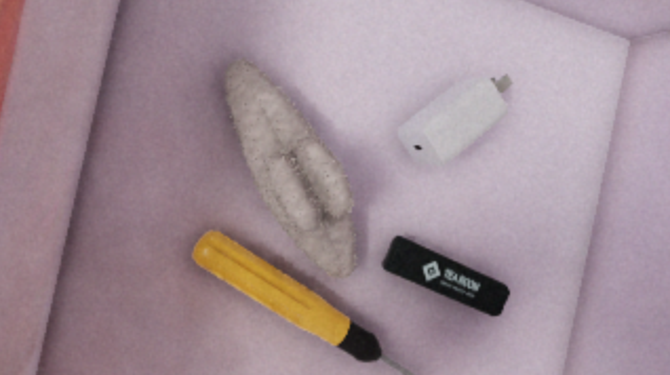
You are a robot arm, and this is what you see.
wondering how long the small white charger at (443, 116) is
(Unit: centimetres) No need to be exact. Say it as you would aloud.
Seven centimetres
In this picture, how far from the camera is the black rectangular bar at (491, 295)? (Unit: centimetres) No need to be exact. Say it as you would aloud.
Twenty-seven centimetres
